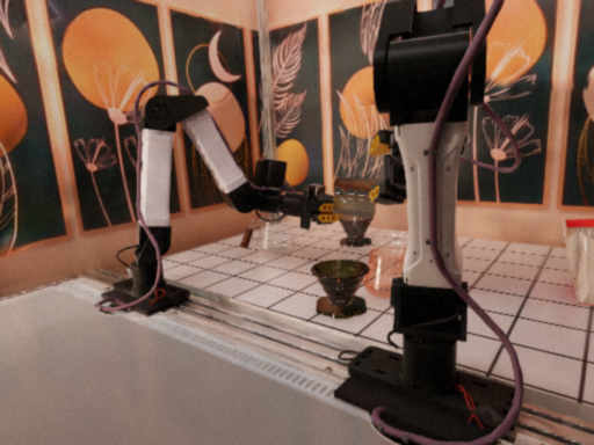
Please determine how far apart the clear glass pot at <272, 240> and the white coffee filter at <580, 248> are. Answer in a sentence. The segment joining the clear glass pot at <272, 240> and the white coffee filter at <580, 248> has a length of 704 millimeters.
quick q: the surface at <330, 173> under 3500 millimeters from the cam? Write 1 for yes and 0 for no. 1
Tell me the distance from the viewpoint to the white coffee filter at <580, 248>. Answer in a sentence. The distance from the camera to the white coffee filter at <580, 248> is 775 millimeters.
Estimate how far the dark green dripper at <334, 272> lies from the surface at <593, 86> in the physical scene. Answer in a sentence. From the surface at <593, 86> to the dark green dripper at <334, 272> it is 793 millimeters.
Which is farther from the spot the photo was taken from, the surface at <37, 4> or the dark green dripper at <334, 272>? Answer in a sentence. Measured from the camera, the farther of the surface at <37, 4> and the dark green dripper at <334, 272> is the surface at <37, 4>.
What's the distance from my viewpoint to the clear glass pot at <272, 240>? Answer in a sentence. From the look of it, the clear glass pot at <272, 240> is 1103 millimeters from the camera.
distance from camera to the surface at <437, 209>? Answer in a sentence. From where the picture was taken, the surface at <437, 209> is about 394 millimeters away.
